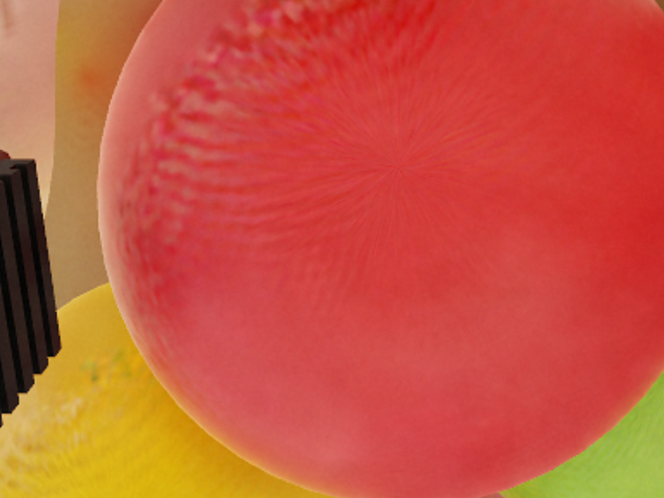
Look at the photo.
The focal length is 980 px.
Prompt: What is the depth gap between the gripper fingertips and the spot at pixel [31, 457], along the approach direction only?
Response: 7 millimetres

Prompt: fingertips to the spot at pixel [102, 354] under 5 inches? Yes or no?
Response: yes

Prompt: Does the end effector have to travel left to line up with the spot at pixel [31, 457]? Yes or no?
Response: yes

